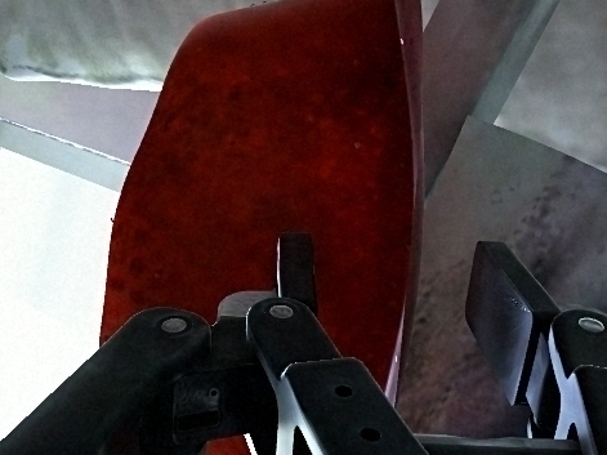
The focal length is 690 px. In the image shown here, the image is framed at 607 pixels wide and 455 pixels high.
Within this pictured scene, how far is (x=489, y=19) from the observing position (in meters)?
0.240

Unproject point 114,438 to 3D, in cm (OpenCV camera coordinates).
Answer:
(-2.5, 2.8, 9.2)

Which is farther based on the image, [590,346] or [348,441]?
[590,346]

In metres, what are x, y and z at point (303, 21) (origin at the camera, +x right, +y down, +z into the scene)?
(0.000, -0.059, 0.200)

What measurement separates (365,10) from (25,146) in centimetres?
107.5

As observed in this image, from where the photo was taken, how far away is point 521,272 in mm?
150

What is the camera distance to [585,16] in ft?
1.086

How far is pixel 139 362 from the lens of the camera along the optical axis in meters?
0.104

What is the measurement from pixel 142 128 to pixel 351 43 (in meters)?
0.753

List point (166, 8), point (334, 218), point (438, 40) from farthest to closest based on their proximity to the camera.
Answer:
point (166, 8) > point (438, 40) > point (334, 218)

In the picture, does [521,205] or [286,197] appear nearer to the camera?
[286,197]

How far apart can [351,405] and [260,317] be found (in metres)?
0.032

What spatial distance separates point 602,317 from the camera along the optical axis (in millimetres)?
127

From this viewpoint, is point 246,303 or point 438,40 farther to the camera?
point 438,40

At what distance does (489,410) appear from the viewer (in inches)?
7.63

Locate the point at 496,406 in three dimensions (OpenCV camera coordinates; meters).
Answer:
(0.053, 0.049, 0.192)

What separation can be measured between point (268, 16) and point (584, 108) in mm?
215

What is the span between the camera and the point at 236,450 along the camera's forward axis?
0.225 metres

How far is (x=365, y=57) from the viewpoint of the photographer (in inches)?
7.49

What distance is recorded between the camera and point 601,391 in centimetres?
9.9

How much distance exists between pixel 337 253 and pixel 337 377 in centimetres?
9.0

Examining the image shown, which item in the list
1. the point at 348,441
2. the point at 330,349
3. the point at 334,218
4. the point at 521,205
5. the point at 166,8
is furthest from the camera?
the point at 166,8

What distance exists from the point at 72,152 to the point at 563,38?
2.977 feet
